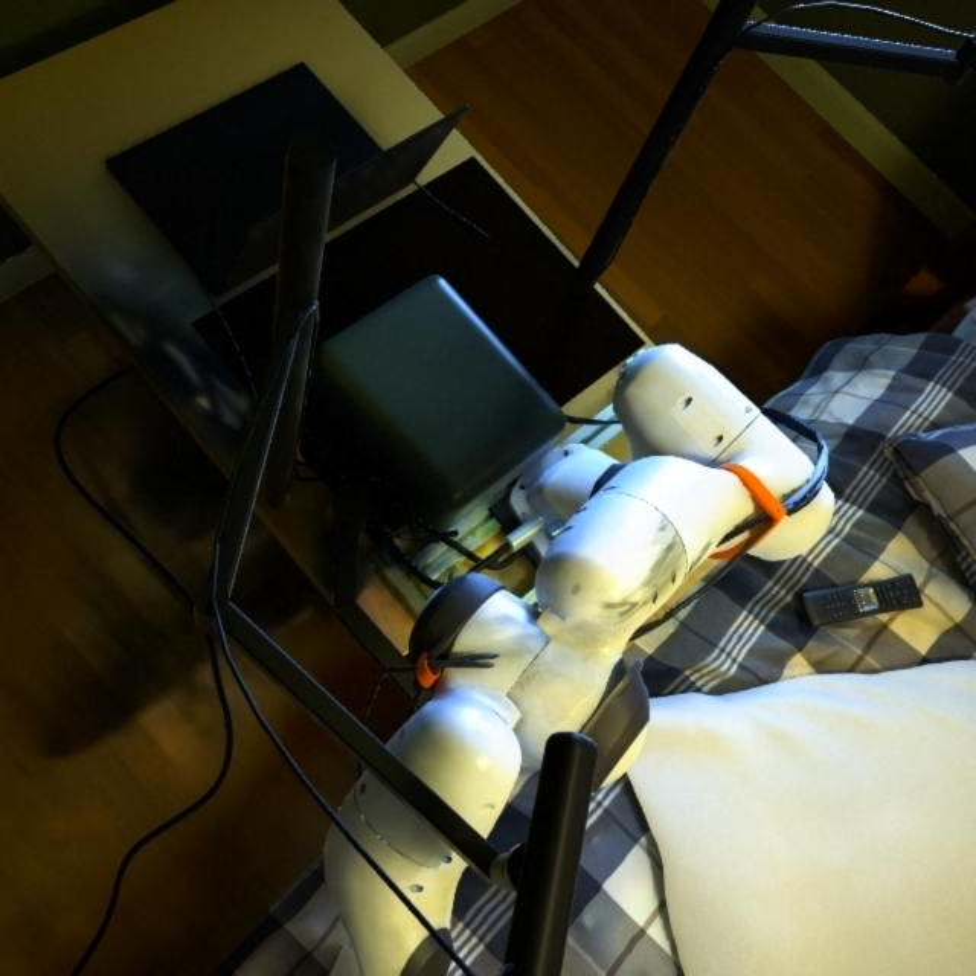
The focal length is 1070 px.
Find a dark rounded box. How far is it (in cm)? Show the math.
Pixel: (432, 395)
Edges: (364, 317), (507, 484)
Apparent span = sqrt((507 - 364)^2 + (484 - 317)^2) = 220 px
Physical span ≈ 27.5 cm
Distance = focal length * physical span / apparent span = 1070 * 27.5 / 220 = 133.8 cm
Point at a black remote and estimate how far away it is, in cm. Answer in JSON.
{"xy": [885, 598], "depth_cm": 157.3}
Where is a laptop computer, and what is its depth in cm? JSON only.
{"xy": [231, 160], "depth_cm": 150.5}
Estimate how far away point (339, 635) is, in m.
2.05
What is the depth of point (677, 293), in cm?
251.4
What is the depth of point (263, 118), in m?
1.54
